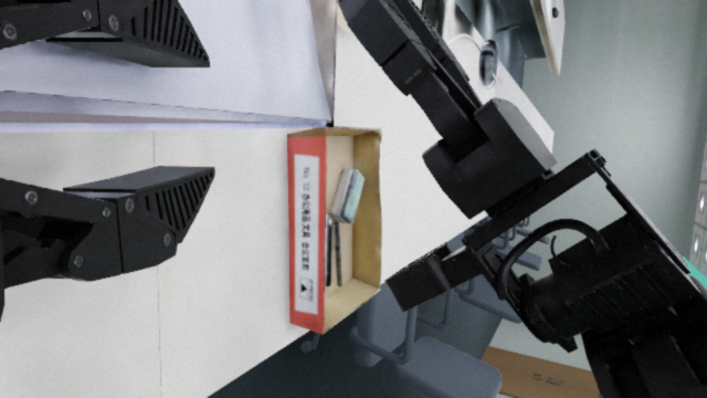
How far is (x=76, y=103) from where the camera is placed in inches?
6.80

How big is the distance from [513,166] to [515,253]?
0.074m

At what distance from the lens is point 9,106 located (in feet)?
0.498

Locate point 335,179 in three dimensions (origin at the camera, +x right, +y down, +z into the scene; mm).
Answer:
(-35, -37, 813)

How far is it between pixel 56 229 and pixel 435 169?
7.92 inches

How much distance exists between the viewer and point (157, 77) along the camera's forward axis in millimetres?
199

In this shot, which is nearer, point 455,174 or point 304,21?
point 455,174

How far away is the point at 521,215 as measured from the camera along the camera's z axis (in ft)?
0.900

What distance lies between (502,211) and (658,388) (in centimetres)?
12.8

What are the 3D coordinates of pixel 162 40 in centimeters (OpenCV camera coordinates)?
(-6.8, -5.6, 15.2)

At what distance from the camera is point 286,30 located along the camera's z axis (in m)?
0.303

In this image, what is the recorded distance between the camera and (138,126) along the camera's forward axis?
8.02 inches

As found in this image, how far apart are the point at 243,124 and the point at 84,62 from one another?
104 mm

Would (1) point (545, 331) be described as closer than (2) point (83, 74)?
No

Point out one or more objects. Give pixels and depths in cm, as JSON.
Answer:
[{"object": "teal-topped rectangular block", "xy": [346, 206], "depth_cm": 79.4}, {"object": "dark pen", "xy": [336, 243], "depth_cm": 82.7}]

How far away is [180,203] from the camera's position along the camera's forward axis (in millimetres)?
168

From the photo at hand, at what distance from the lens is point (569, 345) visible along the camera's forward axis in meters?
0.279

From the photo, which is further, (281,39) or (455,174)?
(281,39)
